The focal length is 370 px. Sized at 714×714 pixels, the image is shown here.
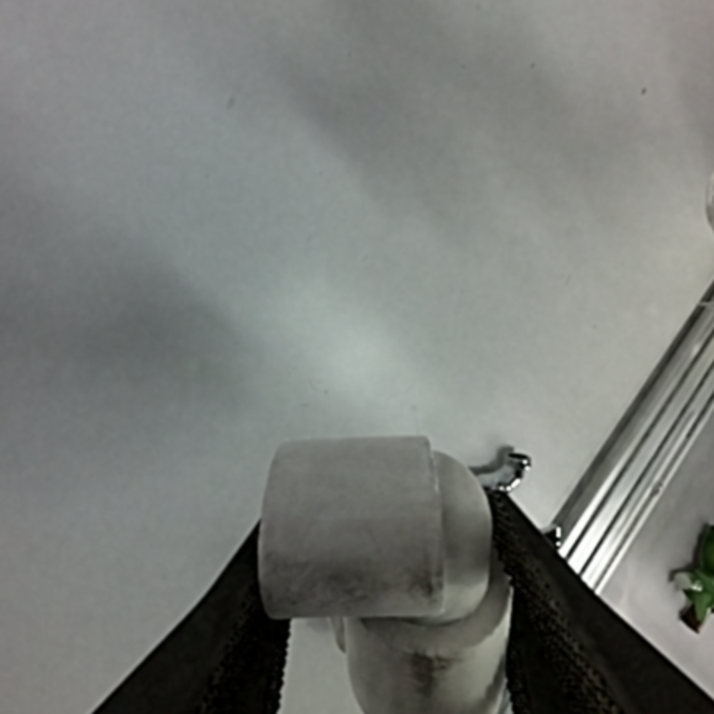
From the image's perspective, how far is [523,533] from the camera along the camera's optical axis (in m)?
0.08

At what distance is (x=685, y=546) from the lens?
408 mm

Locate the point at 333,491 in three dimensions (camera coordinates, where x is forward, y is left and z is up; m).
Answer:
(0.070, 0.004, -0.023)

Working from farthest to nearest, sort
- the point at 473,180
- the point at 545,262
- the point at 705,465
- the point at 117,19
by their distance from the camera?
the point at 705,465 > the point at 545,262 > the point at 473,180 > the point at 117,19

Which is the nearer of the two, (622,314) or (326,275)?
(326,275)

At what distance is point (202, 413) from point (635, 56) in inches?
15.04

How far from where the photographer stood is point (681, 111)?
0.916 ft

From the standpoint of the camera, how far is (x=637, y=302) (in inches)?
12.13

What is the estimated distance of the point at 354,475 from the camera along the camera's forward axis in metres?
0.07

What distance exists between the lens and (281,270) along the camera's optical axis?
0.19 meters

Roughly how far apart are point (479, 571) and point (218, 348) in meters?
0.15

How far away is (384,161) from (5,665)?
0.977ft

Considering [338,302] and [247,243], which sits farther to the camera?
[338,302]

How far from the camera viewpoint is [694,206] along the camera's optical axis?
31.2cm

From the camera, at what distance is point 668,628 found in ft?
1.41

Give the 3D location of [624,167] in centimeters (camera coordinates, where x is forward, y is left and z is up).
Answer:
(26.8, -20.7, 14.8)
